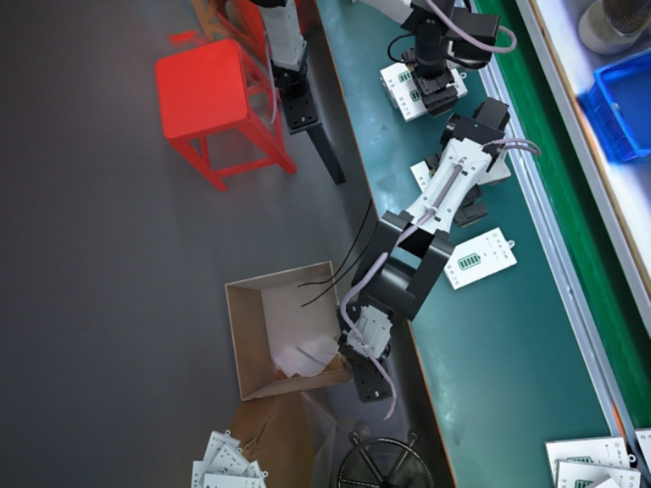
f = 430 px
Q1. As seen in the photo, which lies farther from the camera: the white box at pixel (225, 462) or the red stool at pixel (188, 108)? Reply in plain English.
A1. The red stool, by depth.

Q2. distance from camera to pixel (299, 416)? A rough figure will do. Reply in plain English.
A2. 125 cm.

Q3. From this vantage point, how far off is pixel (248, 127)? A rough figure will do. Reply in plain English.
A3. Estimated at 136 cm.

